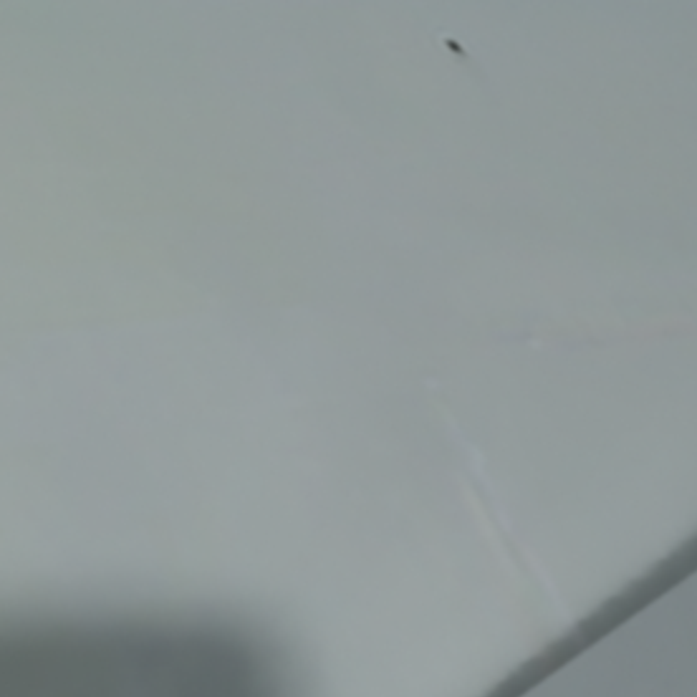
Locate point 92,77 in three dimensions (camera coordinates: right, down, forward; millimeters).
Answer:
(-66, -70, 257)

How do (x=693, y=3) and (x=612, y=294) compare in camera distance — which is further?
(x=693, y=3)

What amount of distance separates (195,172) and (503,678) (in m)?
0.140

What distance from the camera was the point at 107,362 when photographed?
182 millimetres

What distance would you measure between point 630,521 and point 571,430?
0.023 metres

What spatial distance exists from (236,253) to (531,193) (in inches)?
3.41

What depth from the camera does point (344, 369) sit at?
0.196 m

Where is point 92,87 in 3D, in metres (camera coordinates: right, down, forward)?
(-0.066, -0.066, 0.254)

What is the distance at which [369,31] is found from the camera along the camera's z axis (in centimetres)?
31.1

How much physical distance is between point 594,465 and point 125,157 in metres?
0.128

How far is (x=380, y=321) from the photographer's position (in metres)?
0.209

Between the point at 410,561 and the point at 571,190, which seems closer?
the point at 410,561

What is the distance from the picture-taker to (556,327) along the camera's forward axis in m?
0.222

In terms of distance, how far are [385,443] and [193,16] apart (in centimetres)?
16.7

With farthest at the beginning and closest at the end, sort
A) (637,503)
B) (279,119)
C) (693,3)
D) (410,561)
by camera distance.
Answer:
(693,3)
(279,119)
(637,503)
(410,561)

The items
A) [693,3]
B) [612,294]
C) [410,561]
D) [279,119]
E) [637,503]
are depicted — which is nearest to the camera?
[410,561]

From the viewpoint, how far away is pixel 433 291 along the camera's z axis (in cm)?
22.1

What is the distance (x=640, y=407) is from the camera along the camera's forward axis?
20.7 cm

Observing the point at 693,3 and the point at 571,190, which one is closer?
the point at 571,190

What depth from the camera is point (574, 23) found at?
34.9 centimetres

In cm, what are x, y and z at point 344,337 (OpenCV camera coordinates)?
(-0.1, -0.2, 20.3)

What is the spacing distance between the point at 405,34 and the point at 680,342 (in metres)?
0.141

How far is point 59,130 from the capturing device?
9.30 inches
